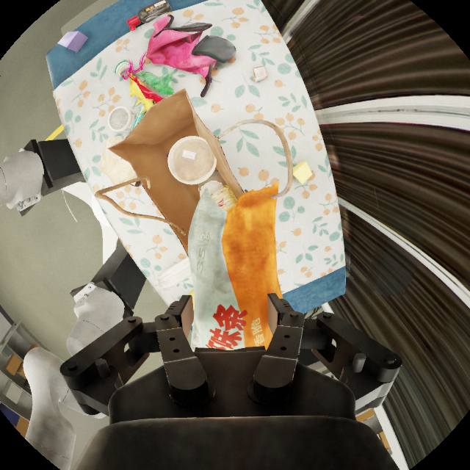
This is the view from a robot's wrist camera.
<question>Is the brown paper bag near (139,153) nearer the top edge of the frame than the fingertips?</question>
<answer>Yes.</answer>
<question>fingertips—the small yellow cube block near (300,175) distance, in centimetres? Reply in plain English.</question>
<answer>About 38.0cm straight-line.</answer>
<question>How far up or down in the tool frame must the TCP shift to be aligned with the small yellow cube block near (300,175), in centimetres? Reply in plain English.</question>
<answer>Go 16.9cm up.</answer>
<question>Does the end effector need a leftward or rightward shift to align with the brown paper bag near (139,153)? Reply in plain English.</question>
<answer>Should be left.</answer>
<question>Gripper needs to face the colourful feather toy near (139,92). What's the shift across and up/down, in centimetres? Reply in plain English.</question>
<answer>About 19.2cm to the left and 34.4cm up.</answer>
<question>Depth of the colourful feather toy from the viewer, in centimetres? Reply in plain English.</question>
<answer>Roughly 32.1cm from the viewpoint.</answer>
